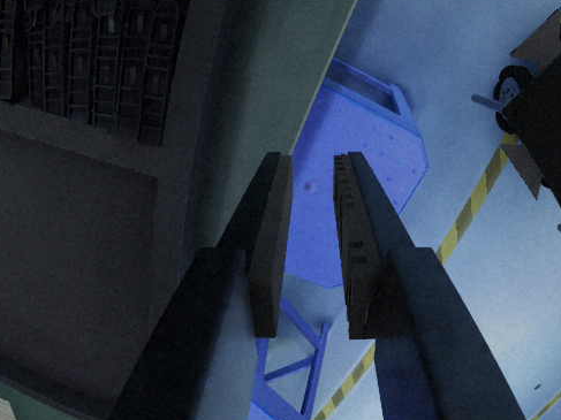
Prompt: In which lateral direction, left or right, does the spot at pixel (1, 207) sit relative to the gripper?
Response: left

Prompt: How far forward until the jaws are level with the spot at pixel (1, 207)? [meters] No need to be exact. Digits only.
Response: 0.07

